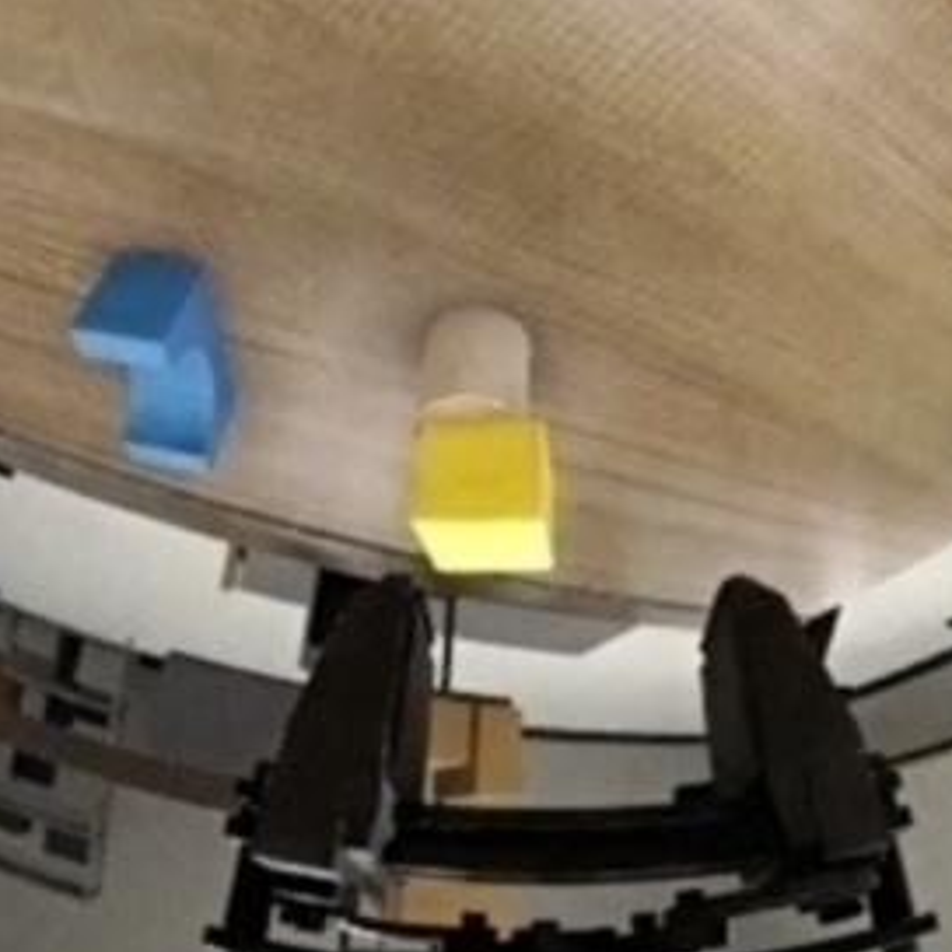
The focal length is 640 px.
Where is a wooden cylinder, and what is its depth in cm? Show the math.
Location: (484, 369)
Edge pixels: (423, 374), (527, 374)
Apparent span = 527 - 423 = 104 px
Physical span ≈ 2.6 cm
Depth = focal length × physical span / apparent span = 640 × 2.6 / 104 = 16.0 cm
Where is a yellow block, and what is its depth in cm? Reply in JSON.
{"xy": [463, 467], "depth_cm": 14.3}
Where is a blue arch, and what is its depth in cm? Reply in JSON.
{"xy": [145, 320], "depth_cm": 13.5}
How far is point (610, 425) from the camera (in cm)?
20.7
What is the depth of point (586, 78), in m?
0.118
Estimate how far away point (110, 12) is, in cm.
9.6
